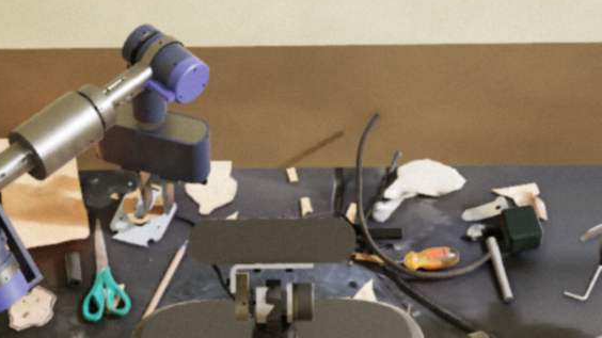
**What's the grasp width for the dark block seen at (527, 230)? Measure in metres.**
0.05 m.

